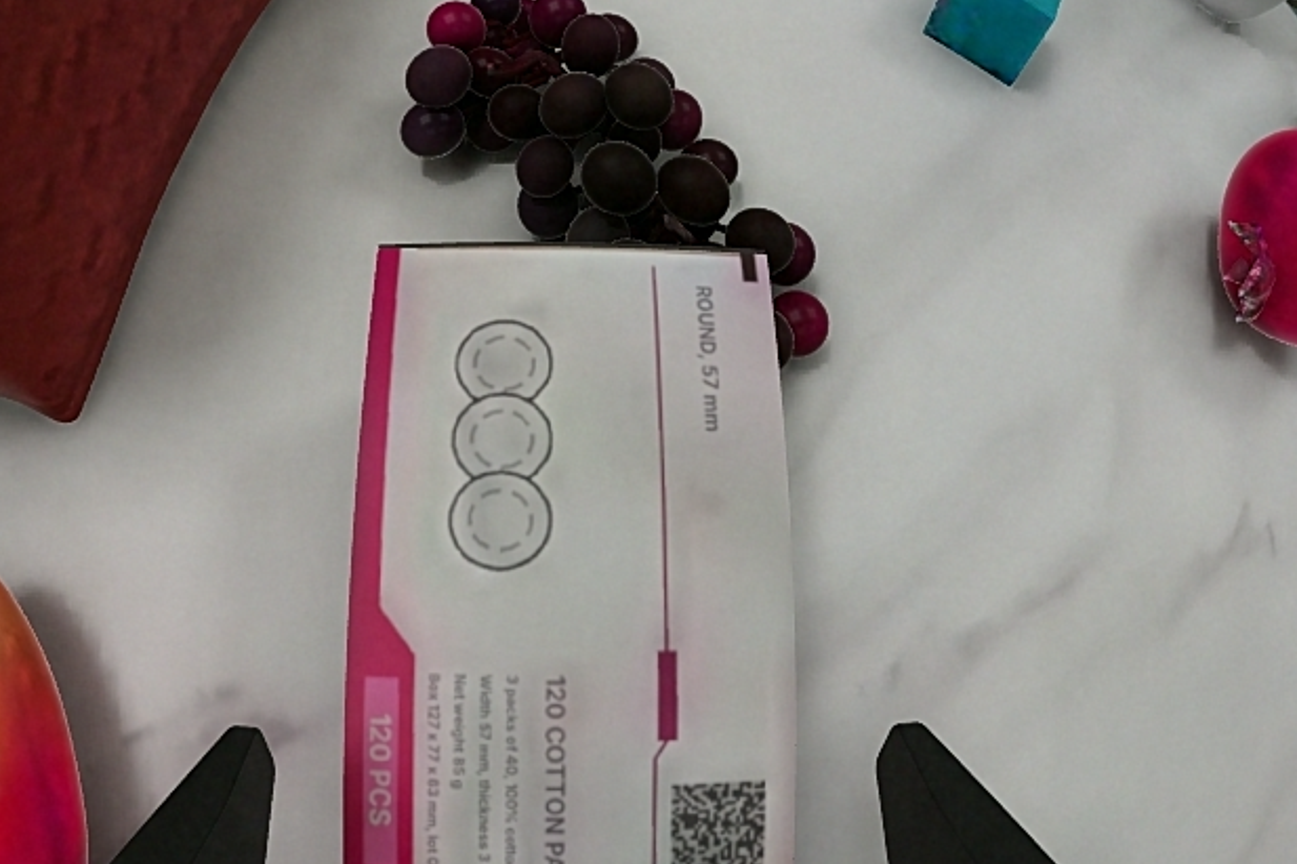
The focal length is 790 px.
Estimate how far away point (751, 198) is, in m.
0.223
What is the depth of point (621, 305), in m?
0.144
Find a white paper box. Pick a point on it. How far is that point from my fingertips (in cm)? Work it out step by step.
Where the fingertips would meet: at (580, 758), depth ≈ 10.3 cm
White paper box: at (583, 387), depth ≈ 14.0 cm
Forward = object depth - fingertip depth = 14.0 - 10.3 = 3.7 cm
Right of the fingertips ≈ 0.2 cm
Down from the fingertips ≈ -5.5 cm
Total distance = √(forward² + right² + down²) = √(3.7² + 0.2² + (-5.5)²) = 6.6 cm
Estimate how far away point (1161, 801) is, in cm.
18.0
